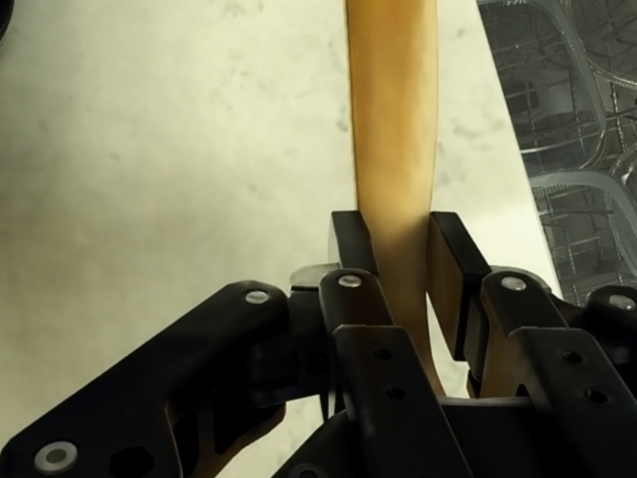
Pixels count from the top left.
the surface at (567,461) depth (from camera) (cm):
9
range the surface at (27,78) to the surface at (567,461) (cm):
27
the surface at (335,462) camera depth (cm):
9
closer one (the surface at (125,398), the surface at (508,127)):
surface at (125,398)
the surface at (314,252) depth estimate (cm):
29
the surface at (255,147) depth (cm):
28
viewer distance to the surface at (27,78) (cm):
28
